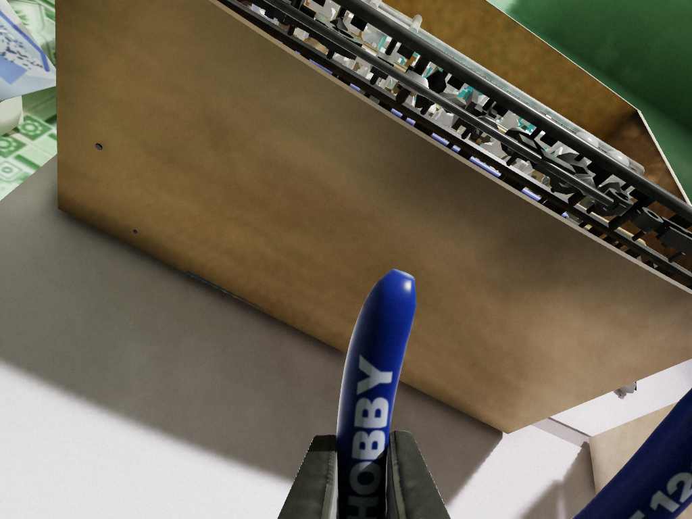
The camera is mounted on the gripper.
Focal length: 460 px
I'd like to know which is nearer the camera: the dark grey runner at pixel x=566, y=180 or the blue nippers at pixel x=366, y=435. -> the blue nippers
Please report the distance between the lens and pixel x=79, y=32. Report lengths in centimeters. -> ~17.5 cm
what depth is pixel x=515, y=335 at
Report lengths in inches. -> ~9.0 in
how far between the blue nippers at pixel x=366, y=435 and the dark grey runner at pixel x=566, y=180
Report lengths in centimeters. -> ~11.9 cm
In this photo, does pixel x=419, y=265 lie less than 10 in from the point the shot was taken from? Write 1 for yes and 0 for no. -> 1
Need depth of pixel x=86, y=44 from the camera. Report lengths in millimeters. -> ~178 mm
